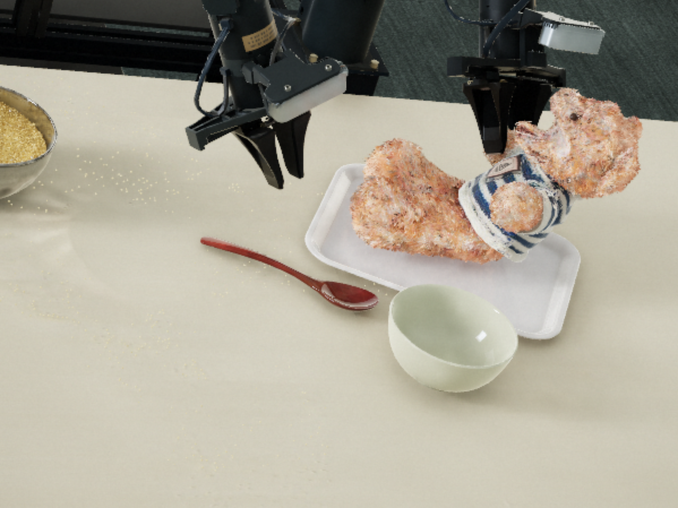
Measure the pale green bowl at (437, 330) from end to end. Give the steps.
Real size ≈ 12.1 cm
Opposite edges: (389, 334), (518, 343)
Size in pixels = sqrt((518 - 389)^2 + (343 - 334)^2) = 129 px
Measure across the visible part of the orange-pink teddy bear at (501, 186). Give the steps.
Real size ≈ 28.3 cm
Opposite edges: (354, 230), (638, 146)
Size in pixels = sqrt((638 - 354)^2 + (230 - 146)^2) = 296 px
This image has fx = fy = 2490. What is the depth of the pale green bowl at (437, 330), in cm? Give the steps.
Distance = focal length * real size / size in pixels = 2490 * 12.1 / 129 = 233.6 cm
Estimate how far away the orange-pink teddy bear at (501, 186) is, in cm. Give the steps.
Distance = focal length * real size / size in pixels = 2490 * 28.3 / 296 = 238.1 cm
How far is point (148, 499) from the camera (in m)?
2.03
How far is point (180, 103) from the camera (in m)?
2.55
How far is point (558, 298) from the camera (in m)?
2.44
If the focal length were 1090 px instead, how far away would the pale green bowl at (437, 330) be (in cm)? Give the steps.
Distance = focal length * real size / size in pixels = 1090 * 12.1 / 129 = 102.2 cm
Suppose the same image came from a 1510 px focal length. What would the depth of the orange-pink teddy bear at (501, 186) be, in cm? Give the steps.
Distance = focal length * real size / size in pixels = 1510 * 28.3 / 296 = 144.4 cm
